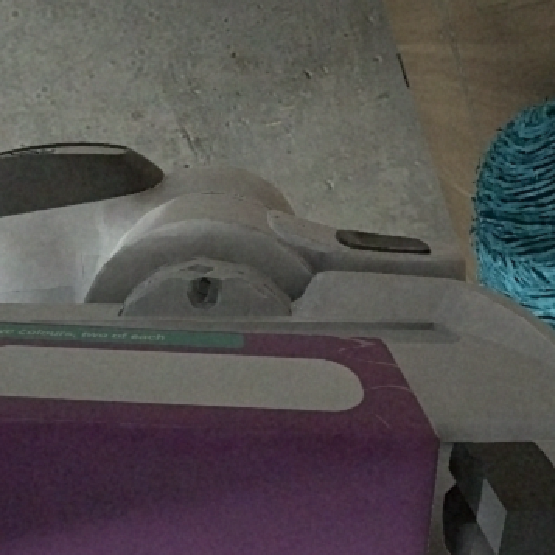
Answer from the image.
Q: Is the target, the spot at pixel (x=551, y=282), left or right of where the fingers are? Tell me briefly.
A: Right!
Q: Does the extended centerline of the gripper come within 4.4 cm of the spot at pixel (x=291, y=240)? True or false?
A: True.
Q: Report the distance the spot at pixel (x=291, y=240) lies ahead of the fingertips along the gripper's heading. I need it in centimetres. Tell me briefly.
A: 12.2 cm more.
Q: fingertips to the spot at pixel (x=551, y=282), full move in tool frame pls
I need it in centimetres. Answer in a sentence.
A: Shift 18.2 cm to the right, 5.4 cm down and 24.8 cm forward.
